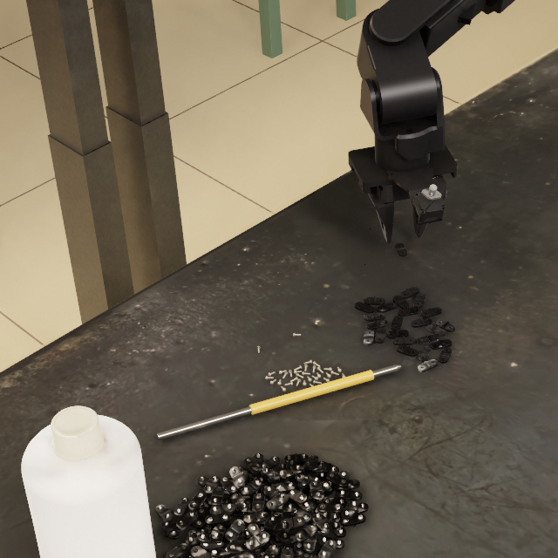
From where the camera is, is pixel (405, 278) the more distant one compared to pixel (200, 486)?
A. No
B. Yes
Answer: B.
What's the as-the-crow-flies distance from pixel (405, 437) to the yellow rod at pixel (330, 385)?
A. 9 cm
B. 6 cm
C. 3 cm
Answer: A.
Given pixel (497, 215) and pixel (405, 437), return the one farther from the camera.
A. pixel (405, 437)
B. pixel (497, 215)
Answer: B.
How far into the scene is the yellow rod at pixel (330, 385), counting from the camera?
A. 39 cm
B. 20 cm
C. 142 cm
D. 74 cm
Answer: C.
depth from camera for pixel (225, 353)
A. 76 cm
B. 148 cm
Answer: B.
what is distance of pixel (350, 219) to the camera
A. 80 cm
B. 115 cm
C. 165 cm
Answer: C.
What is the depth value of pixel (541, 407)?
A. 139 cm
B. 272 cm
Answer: A.
